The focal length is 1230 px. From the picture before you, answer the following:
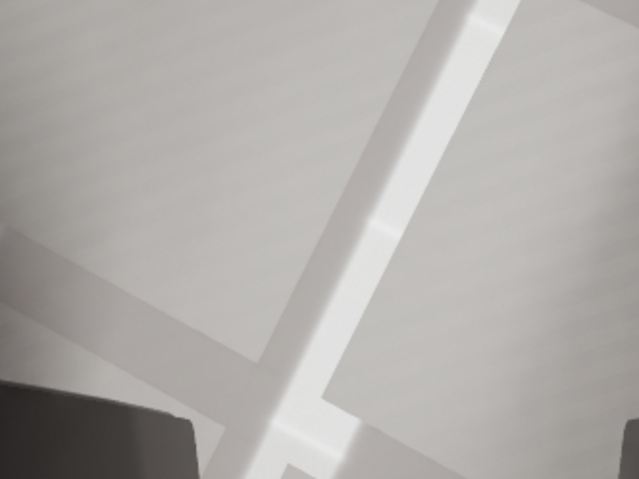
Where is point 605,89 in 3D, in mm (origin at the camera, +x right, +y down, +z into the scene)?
(45, -23, 190)

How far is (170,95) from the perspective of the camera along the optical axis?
0.205 meters

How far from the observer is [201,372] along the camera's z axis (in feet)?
0.670

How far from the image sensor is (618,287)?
0.189 m

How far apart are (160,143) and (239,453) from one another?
52 millimetres

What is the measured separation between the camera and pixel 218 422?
0.667 ft

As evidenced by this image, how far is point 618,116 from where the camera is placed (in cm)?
18.9

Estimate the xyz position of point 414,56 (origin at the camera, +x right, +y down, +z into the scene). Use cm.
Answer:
(1.5, -2.9, 19.6)

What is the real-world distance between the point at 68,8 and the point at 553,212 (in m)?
0.088

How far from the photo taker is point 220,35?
0.668 ft

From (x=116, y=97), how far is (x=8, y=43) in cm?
2.1

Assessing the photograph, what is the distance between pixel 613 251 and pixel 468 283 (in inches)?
0.91

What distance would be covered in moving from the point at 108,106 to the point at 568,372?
8.7 centimetres

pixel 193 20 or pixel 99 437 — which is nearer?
pixel 99 437

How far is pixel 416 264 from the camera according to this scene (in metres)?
0.196

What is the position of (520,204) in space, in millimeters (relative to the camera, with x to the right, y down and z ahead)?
(32, -5, 192)

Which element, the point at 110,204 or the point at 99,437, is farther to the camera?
the point at 110,204

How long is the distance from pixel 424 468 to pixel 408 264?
0.032 metres

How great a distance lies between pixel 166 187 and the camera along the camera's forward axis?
206 millimetres

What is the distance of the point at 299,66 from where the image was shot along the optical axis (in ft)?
0.658
